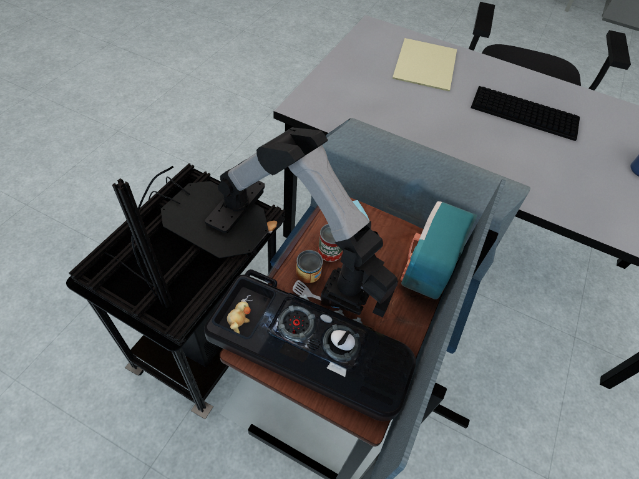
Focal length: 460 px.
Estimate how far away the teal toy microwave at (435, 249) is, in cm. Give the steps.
Actual span ~ 23.7 cm
Opposite edges: (418, 292), (454, 205)
Span in pixels = sqrt((454 - 418)**2 + (292 - 205)**2) = 94 px
Distance from the camera = focal length * actual span / span in pixels = 460 * 23.7 / 94 = 116.0 cm
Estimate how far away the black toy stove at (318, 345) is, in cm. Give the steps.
Actual span ~ 46.7 cm
Opposite edges: (221, 300), (408, 388)
Span in pixels = sqrt((408 - 221)**2 + (388 - 300)**2) = 207 px
Distance from the camera = focal length * actual span / span in pixels = 460 * 46.7 / 207 = 103.8 cm
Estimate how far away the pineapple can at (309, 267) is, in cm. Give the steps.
Actual span ~ 8.3 cm
Opposite edges: (309, 250), (309, 283)
Span in pixels = 283 - 250 = 33 px
Distance from the camera = focal length * actual span / span in pixels = 460 * 8.3 / 33 = 115.7 cm
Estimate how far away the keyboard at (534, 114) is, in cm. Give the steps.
Actual span ~ 35.6 cm
Opposite edges: (474, 96), (578, 128)
Span in pixels = sqrt((578 - 474)**2 + (128 - 96)**2) = 109 px
Distance from the camera = focal length * actual span / span in pixels = 460 * 35.6 / 109 = 150.2 cm
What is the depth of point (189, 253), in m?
1.205
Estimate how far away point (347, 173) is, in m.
1.418
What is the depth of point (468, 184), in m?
1.301
